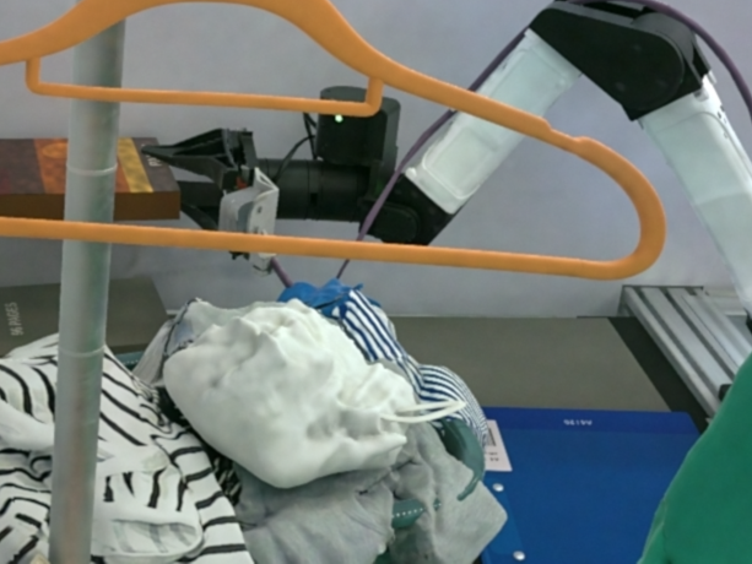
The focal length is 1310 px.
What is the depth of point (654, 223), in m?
0.580
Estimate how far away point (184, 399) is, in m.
0.863
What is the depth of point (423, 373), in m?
1.018
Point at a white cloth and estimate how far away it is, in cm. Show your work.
Location: (292, 395)
Edge pixels: (197, 339), (395, 460)
Span in the image = sqrt((395 - 197)^2 + (460 - 339)^2) = 232 px
True span: about 15.5 cm
Distance from the camera = focal length * true span / span in the image = 1310 * 15.5 / 232 = 87.5 cm
